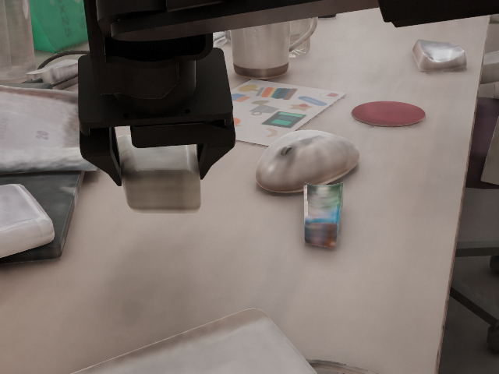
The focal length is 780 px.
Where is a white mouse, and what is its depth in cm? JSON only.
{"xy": [331, 159], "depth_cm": 77.1}
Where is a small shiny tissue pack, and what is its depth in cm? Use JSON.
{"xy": [429, 51], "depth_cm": 116.1}
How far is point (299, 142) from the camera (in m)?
0.779
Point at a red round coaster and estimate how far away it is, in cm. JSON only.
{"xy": [388, 110], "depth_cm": 96.9}
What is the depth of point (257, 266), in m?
0.639
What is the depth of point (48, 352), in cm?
54.1
